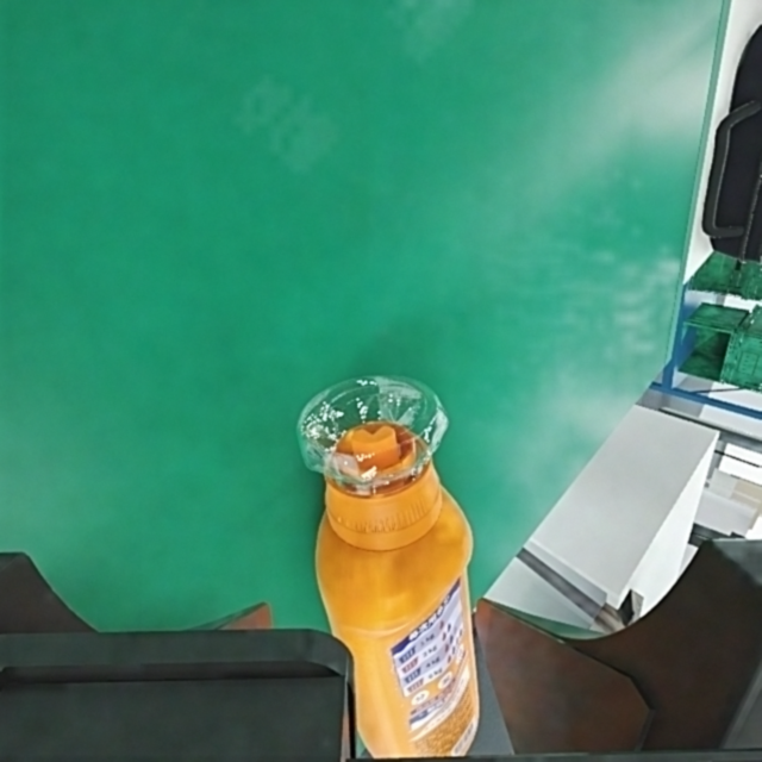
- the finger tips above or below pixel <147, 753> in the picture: above
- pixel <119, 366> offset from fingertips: 9 cm left; 9 cm up; 3 cm forward
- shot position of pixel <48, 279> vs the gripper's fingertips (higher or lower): higher
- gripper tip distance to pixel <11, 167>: 17 cm
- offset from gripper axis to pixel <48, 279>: 10 cm left; 12 cm up
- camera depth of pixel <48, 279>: 12 cm
